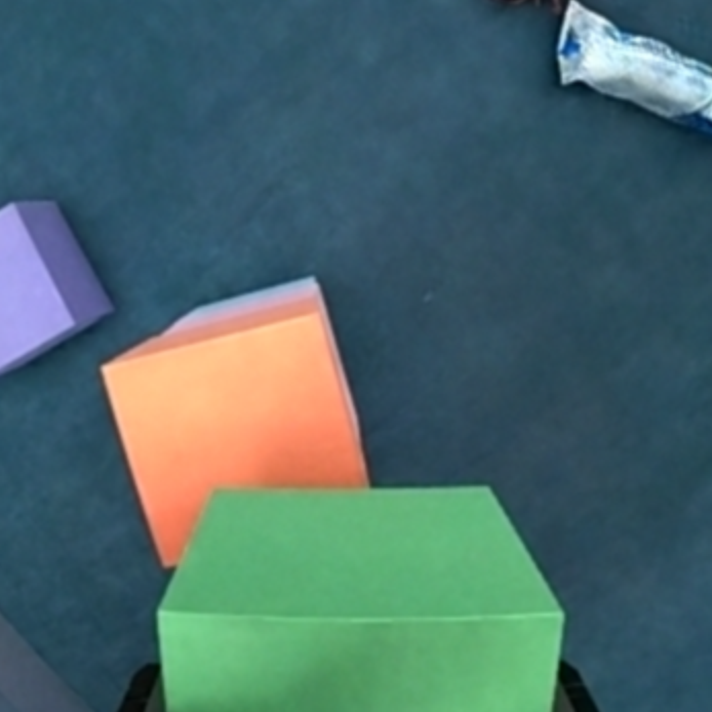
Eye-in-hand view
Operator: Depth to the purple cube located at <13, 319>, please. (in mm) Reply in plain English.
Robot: The purple cube located at <13, 319> lies at roughly 369 millimeters from the camera.
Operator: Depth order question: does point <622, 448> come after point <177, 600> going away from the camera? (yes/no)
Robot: Yes
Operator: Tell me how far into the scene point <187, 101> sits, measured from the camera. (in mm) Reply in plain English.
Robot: The camera's distance to point <187, 101> comes out to 421 millimeters.
